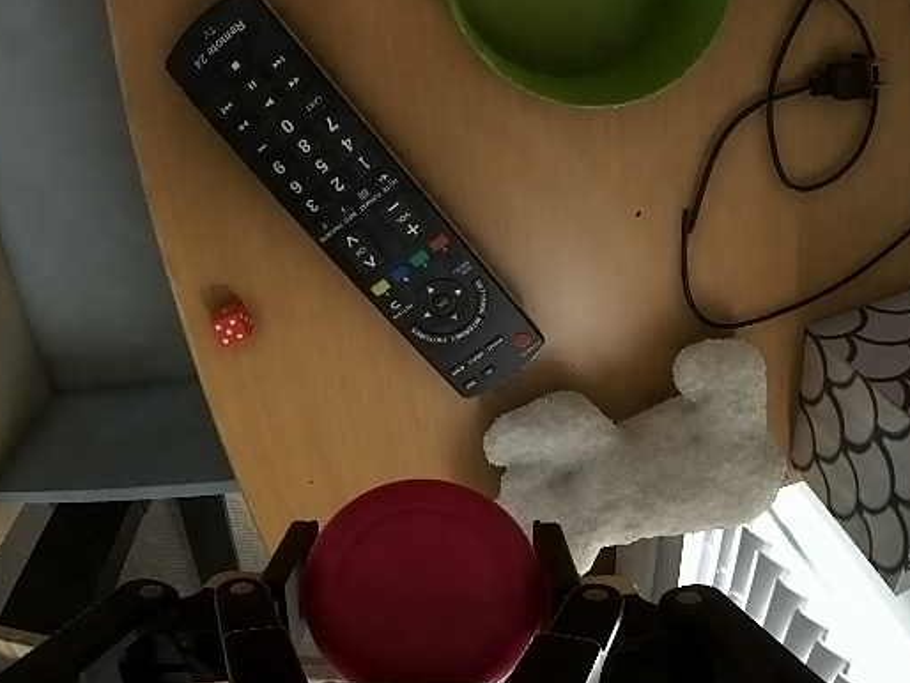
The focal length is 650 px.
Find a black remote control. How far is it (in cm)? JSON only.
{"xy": [255, 78], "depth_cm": 24.4}
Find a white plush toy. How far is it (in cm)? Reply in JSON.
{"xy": [572, 468], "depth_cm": 31.5}
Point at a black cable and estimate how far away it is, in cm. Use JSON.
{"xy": [866, 85], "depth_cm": 28.2}
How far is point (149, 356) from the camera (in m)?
0.564
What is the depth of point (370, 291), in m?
0.283
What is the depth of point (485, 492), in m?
0.361
